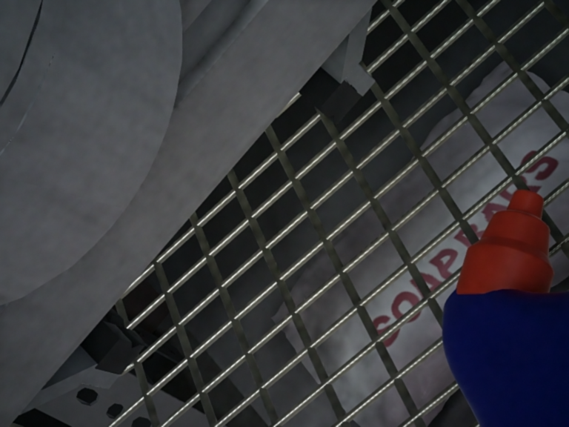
Prompt: I'm trying to tell which is farther from the camera, pixel <281, 334> or the silver wire shopping cart at <247, 209>.
Response: Pixel <281, 334>

Prompt: How far does the camera sit from pixel <353, 299>? In mm, please. Spell it out.
Response: Five hundred forty-three millimetres

Prompt: Now find how far pixel <281, 334> is from the silver wire shopping cart at <247, 209>. In mm, please. Spell it out.
Response: Four hundred twenty millimetres

Prompt: Along the viewing direction, how far away is pixel <121, 10>? In mm, please. Spell it out.
Response: Two hundred twenty-seven millimetres

